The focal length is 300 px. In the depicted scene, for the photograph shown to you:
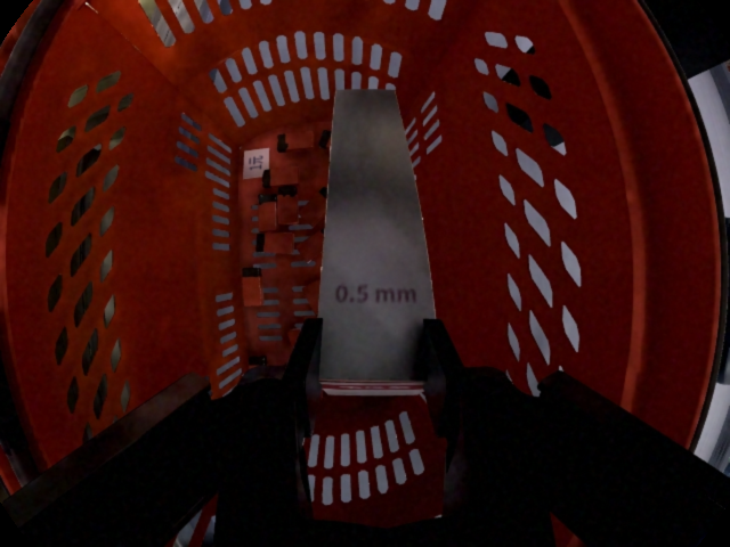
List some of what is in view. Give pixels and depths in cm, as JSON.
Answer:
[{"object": "red plastic basket", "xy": [605, 87], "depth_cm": 7.4}, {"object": "red black block", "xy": [289, 206], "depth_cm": 31.4}]

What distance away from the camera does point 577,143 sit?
9.2cm

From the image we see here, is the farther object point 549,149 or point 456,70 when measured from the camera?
point 456,70

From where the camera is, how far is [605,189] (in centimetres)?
8.3

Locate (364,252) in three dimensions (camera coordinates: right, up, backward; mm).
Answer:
(0, 8, -115)

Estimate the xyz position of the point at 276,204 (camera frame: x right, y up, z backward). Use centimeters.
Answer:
(-9.8, 7.7, -31.4)

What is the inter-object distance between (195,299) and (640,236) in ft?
1.005

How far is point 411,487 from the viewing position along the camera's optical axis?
0.206 meters

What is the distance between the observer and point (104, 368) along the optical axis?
126mm

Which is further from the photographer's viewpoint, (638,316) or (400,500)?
(400,500)

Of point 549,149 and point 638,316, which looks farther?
point 549,149

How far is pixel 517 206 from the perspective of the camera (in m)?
0.141

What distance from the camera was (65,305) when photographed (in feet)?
0.337

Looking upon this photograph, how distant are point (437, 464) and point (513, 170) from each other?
0.761 feet

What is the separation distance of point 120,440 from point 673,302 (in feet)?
0.536

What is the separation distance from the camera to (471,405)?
5.5cm

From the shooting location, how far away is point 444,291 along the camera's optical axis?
242 mm

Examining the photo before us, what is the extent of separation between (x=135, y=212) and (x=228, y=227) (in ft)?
0.450
